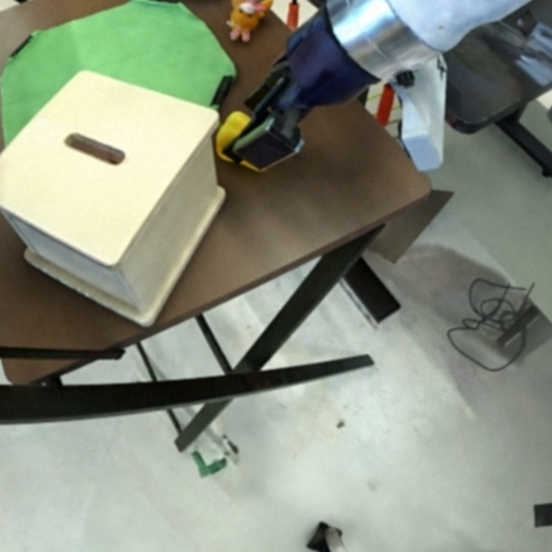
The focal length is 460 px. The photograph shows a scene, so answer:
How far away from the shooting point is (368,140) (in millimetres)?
473

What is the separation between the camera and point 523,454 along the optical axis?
3.195ft

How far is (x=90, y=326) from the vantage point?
37.8 cm

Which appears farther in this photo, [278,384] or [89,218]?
[278,384]

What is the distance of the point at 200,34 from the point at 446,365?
930 mm

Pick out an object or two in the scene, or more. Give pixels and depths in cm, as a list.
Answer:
- wooden box (126, 268): 31.0 cm

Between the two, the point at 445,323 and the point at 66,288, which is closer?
the point at 66,288

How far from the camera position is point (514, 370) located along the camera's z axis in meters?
1.072

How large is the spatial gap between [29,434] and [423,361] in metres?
0.976

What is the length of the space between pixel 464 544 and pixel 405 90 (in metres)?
1.016

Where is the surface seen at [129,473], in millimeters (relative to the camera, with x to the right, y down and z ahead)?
(-334, 460, 964)

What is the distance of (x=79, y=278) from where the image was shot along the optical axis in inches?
15.21

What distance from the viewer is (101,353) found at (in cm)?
35.7

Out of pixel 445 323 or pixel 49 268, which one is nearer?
pixel 49 268

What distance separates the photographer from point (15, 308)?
0.381 metres

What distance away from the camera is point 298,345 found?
1113 millimetres

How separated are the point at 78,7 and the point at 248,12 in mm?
293

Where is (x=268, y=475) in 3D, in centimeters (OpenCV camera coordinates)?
(-2.5, 44.9, 97.4)
